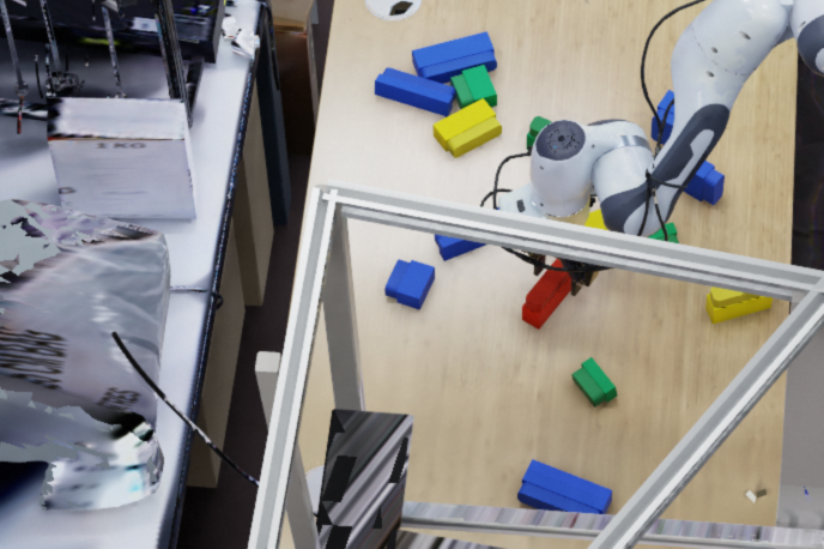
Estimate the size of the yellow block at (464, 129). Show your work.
Real span ≈ 10.0 cm
Opposite edges: (439, 143), (495, 114)
Span in the image = √((495 − 439)² + (143 − 114)²) = 63 px
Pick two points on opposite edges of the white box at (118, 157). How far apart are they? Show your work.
Real span ≈ 21.3 cm
Opposite edges: (51, 157), (192, 159)
Span in the image = √((192 − 51)² + (159 − 157)²) = 141 px
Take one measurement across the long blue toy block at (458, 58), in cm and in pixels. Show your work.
Real span ≈ 13.2 cm
Opposite edges: (415, 70), (494, 49)
Span in the image = √((494 − 415)² + (70 − 49)²) = 82 px
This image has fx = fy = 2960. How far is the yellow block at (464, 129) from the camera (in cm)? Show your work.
Depth = focal length × real span ÷ span in the image = 2960 × 10.0 ÷ 63 = 469.8 cm
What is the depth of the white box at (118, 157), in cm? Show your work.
Depth = focal length × real span ÷ span in the image = 2960 × 21.3 ÷ 141 = 447.1 cm
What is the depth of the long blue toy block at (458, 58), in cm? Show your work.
Depth = focal length × real span ÷ span in the image = 2960 × 13.2 ÷ 82 = 476.5 cm
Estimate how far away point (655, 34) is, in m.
4.80
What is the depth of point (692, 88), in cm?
409.1
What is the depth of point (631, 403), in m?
4.41
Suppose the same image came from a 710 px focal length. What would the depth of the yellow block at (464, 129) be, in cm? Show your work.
Depth = focal length × real span ÷ span in the image = 710 × 10.0 ÷ 63 = 112.7 cm
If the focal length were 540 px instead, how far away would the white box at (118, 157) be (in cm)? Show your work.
Depth = focal length × real span ÷ span in the image = 540 × 21.3 ÷ 141 = 81.6 cm
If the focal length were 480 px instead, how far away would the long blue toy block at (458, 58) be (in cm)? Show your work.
Depth = focal length × real span ÷ span in the image = 480 × 13.2 ÷ 82 = 77.3 cm
